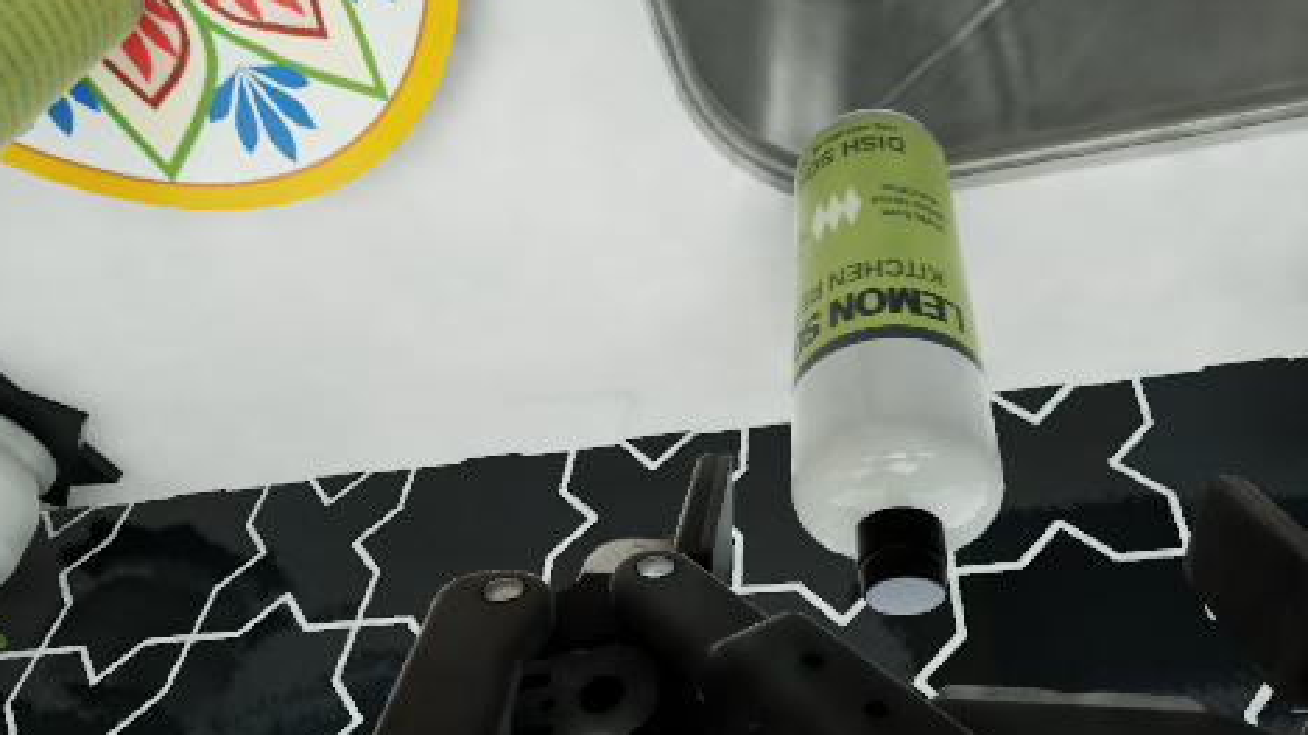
The real width of the dish soap bottle at <901, 244> is roughly 5.9 centimetres.
The dish soap bottle at <901, 244> appears at a camera distance of 27.5 centimetres.
